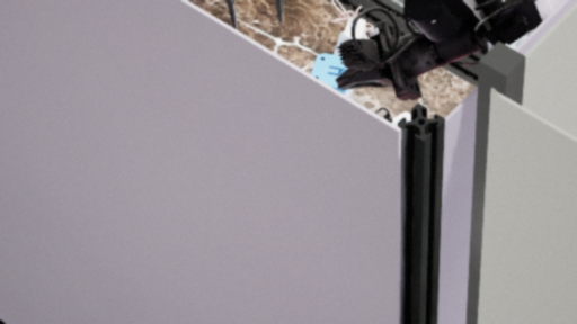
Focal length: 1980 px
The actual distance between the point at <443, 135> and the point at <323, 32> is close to 1.33 m.
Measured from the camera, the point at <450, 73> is 3.02 m away.
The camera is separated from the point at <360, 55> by 2.58 m.
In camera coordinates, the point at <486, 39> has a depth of 2.64 m.
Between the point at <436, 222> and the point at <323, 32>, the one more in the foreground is the point at <436, 222>.
